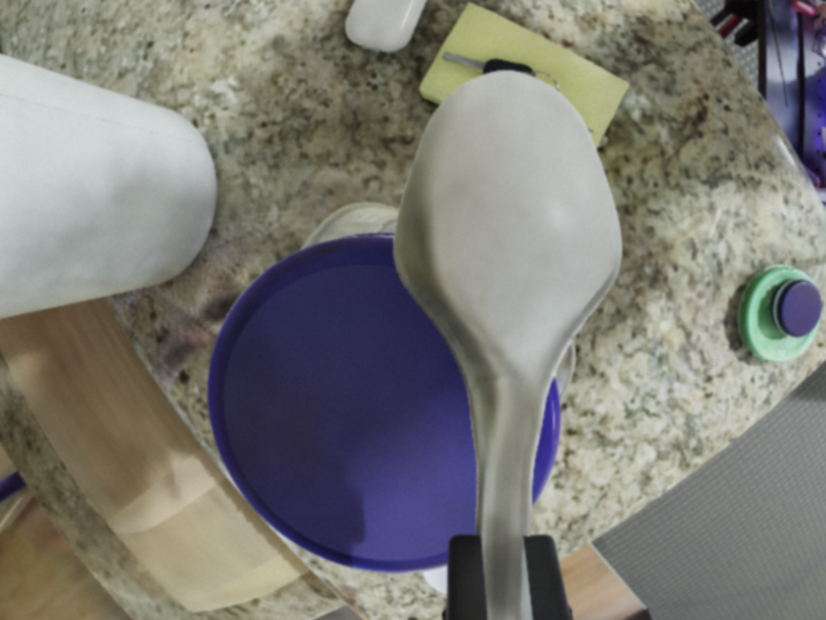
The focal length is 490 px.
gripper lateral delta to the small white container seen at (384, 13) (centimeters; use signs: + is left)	6.1
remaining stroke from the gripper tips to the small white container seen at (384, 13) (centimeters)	20.1
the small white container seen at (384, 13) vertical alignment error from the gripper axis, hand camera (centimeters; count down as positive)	-21.2
